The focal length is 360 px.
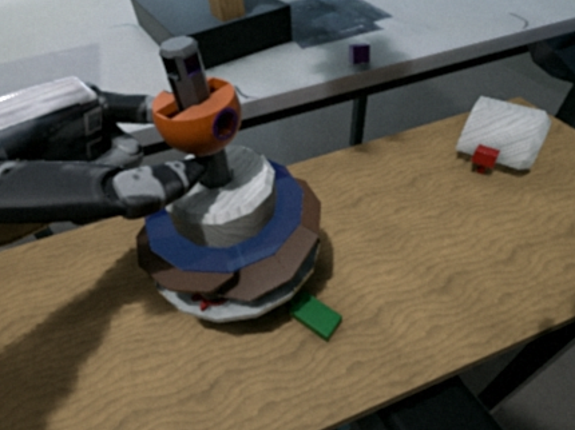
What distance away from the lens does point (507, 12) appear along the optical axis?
41.6cm

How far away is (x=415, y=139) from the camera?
1.354 feet

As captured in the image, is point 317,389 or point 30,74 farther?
point 30,74

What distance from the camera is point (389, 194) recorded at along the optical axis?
359 millimetres

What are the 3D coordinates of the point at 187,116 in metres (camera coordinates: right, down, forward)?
(-0.050, -0.049, 0.175)

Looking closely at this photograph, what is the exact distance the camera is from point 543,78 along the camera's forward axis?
1.697 m

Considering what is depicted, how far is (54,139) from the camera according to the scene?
180 mm

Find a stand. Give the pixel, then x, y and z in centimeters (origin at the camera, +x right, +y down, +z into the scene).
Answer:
(245, 18), at (-4.4, -20.2, 35.4)

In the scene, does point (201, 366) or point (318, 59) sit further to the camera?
point (318, 59)

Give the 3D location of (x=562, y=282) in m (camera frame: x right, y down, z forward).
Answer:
(0.209, 0.050, 0.288)

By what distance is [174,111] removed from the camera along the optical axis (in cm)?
18.7

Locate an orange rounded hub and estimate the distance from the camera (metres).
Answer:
(197, 128), 0.175 metres

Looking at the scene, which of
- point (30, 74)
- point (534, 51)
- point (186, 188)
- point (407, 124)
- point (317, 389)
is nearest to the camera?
point (186, 188)

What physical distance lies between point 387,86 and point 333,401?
336mm

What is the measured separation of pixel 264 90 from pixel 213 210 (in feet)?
0.562

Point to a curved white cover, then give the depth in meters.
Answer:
[515,131], 0.346 meters

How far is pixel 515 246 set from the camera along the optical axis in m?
0.312

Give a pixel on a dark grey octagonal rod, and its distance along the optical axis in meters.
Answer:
(186, 76), 0.169 meters

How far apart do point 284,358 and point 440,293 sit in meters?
0.129

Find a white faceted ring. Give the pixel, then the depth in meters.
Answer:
(227, 222), 0.211 meters

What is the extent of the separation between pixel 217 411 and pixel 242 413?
0.017 metres

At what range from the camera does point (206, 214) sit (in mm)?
210
